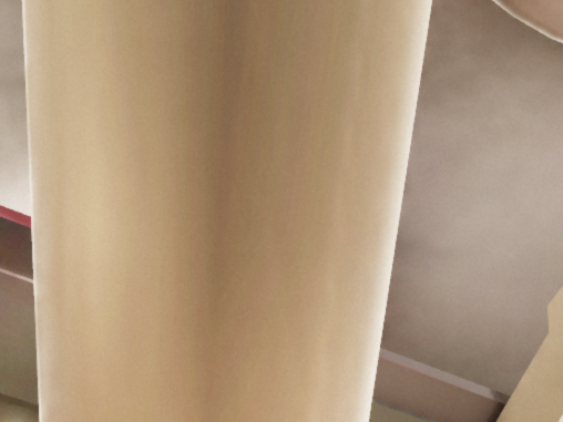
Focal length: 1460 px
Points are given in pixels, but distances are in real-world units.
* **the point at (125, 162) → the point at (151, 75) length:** 4 millimetres
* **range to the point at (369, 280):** 62 millimetres
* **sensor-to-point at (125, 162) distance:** 55 millimetres
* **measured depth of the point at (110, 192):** 56 millimetres
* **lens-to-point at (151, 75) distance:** 53 millimetres
